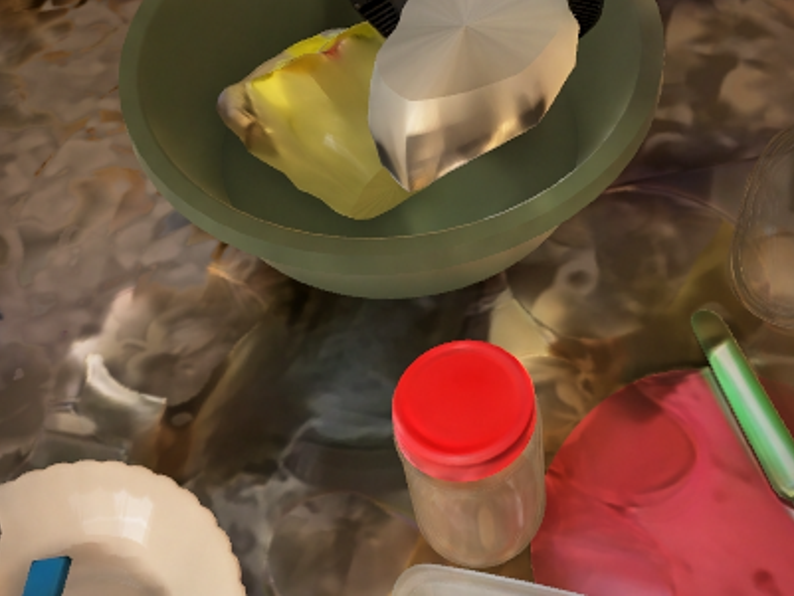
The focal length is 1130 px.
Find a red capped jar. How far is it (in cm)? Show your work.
Position in the image: (484, 529)
Edges: (413, 508), (544, 472)
Size in pixels = √((544 − 413)² + (508 − 472)²) = 136 px
Physical size ≈ 5.9 cm
Depth = focal length × physical size ÷ size in pixels = 1130 × 5.9 ÷ 136 = 49.0 cm
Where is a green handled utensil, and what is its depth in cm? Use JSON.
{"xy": [767, 440], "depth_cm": 53.3}
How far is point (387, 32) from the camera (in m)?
0.611
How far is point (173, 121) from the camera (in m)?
0.630
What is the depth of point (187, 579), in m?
0.496
